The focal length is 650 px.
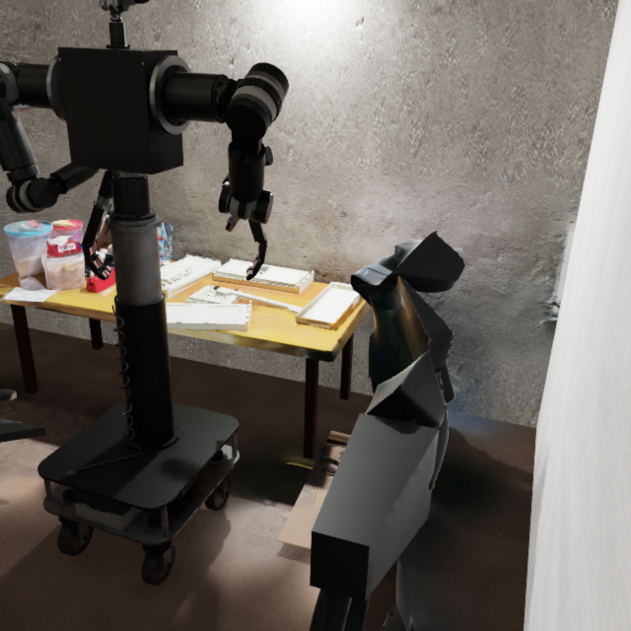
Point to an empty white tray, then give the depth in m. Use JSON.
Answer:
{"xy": [322, 306], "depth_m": 3.077}

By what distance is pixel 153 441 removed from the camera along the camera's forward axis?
2.36 m

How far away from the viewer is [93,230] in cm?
231.8

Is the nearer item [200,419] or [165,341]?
[165,341]

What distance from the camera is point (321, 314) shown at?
299.0 cm

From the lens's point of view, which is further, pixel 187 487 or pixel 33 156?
pixel 187 487

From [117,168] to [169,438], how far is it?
100.1 cm

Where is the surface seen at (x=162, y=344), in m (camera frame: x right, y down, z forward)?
(-0.529, 0.100, 2.250)

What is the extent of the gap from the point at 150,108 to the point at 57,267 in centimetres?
150.5

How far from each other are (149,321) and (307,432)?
1065 mm

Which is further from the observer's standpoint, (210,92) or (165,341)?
(165,341)

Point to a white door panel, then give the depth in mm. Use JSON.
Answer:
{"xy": [292, 276], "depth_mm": 3298}

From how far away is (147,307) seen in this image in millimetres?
2159

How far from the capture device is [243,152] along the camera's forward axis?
6.131 feet

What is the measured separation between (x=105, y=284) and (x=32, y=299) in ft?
1.12

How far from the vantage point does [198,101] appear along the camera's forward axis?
5.923 feet

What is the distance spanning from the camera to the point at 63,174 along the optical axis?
2134 millimetres

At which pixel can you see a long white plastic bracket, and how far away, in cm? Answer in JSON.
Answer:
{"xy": [281, 305], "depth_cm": 303.7}

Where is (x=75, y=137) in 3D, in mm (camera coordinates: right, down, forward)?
(-727, -539, 1974)

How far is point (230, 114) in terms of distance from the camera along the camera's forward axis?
5.776 ft
